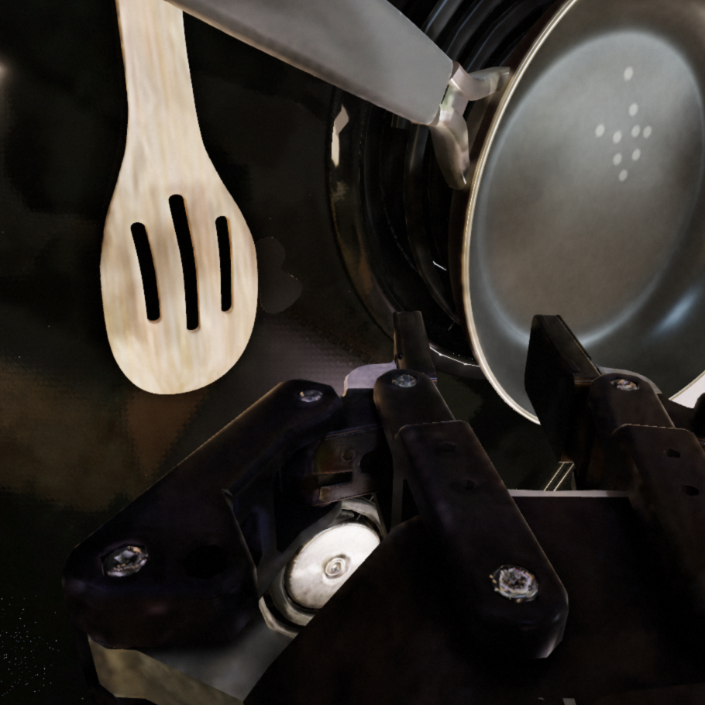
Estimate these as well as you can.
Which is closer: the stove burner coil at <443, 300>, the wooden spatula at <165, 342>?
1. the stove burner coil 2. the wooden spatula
2.
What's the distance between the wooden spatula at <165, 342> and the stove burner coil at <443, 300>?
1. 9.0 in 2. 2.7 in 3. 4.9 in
3.
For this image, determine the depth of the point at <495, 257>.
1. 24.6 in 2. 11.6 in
2.
